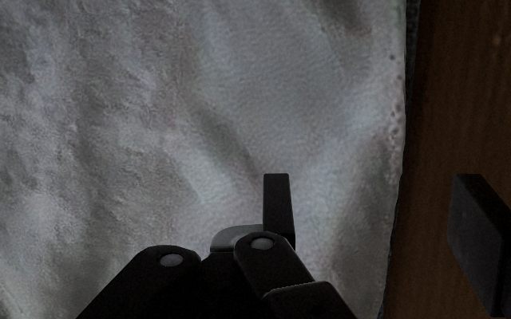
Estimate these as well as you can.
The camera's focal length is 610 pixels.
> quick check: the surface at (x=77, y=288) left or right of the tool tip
left
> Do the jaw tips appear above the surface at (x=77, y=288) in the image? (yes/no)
yes
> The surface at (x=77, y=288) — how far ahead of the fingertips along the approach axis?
23 millimetres
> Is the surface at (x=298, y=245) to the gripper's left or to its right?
left
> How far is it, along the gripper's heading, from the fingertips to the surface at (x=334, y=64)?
24 millimetres
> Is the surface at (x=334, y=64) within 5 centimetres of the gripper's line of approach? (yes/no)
yes
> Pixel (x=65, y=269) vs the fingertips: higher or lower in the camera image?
lower
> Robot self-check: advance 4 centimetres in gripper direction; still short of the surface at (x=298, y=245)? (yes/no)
no
